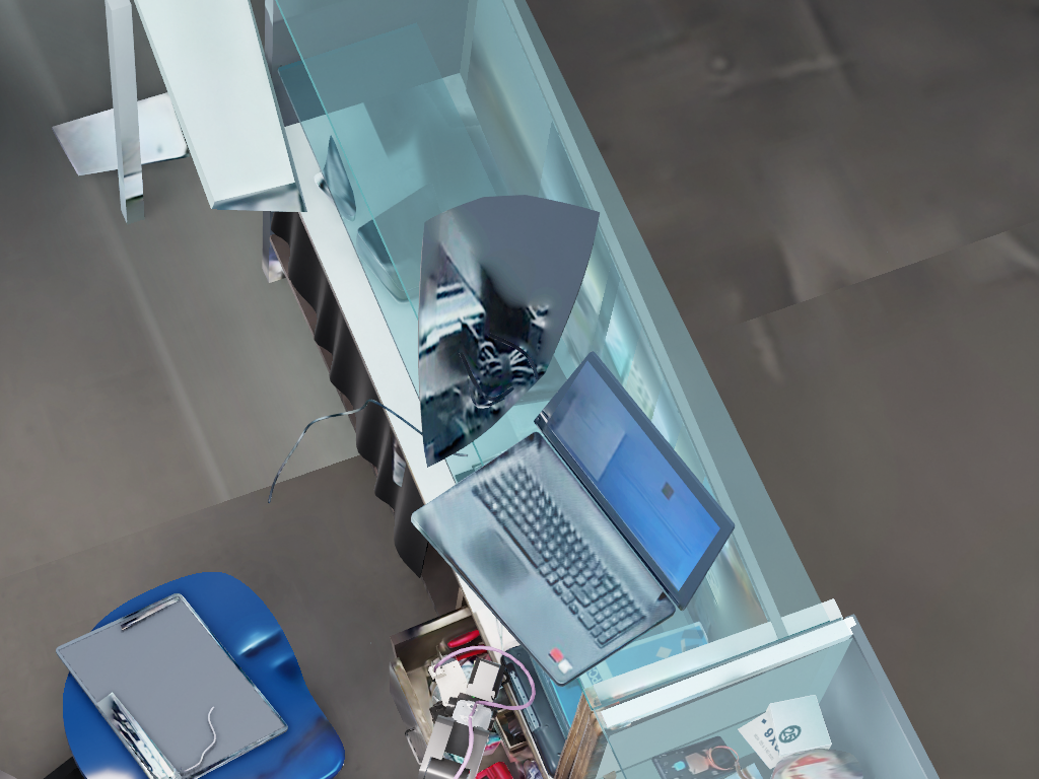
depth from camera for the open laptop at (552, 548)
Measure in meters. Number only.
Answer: 4.48
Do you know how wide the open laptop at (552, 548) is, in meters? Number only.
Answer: 0.41
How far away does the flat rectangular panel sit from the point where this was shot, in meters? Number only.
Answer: 4.90
